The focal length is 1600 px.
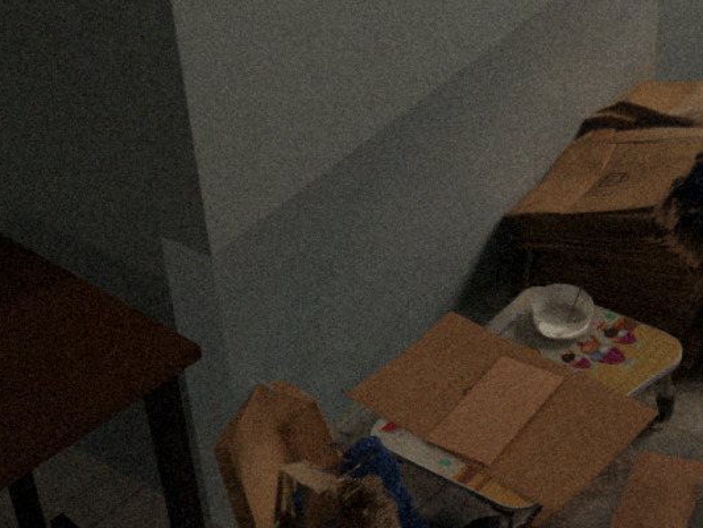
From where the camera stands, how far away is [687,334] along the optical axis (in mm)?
3289

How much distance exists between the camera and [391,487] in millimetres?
2801

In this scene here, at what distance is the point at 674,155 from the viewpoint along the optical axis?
3.359 m

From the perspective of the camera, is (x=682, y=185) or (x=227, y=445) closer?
(x=227, y=445)

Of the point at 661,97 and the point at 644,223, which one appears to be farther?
the point at 661,97

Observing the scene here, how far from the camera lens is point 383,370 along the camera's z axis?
3.089m

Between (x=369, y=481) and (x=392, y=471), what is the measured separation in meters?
0.088

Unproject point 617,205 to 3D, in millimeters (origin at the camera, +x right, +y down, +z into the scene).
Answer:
(541, -119, 3252)

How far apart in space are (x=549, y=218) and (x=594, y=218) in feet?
0.401

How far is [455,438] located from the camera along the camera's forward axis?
2.910 meters

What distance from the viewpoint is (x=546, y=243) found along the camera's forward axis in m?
3.383

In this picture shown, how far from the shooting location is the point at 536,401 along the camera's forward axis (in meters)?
2.963

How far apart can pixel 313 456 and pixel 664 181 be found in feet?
3.091

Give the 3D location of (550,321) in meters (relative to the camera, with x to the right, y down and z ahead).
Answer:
(0.394, 0.113, 3.167)

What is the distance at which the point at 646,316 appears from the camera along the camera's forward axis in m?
3.321

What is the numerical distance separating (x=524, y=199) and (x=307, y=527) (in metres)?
0.949

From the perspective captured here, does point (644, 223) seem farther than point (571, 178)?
No
